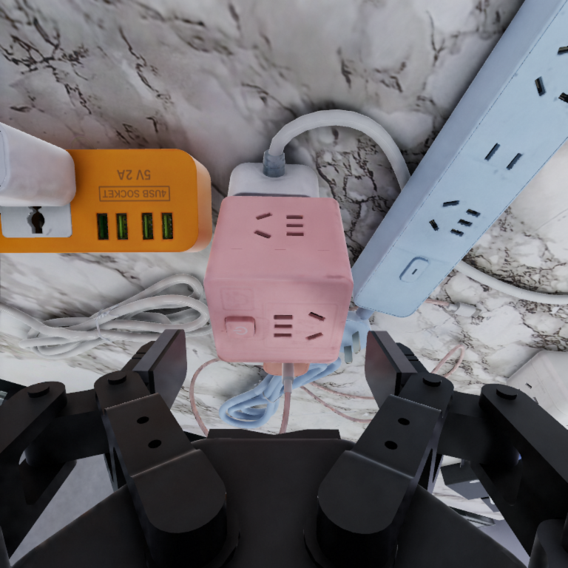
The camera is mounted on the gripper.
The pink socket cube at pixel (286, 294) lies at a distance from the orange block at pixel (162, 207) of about 78 mm.
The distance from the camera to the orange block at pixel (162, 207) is 174 mm.
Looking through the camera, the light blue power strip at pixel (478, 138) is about 160 mm away.
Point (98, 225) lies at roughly 176 mm from the camera.
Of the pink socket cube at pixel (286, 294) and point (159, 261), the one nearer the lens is the pink socket cube at pixel (286, 294).
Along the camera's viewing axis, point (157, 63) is 167 mm out.
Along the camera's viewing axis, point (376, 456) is 69 mm out.
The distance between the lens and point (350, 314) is 265 mm.
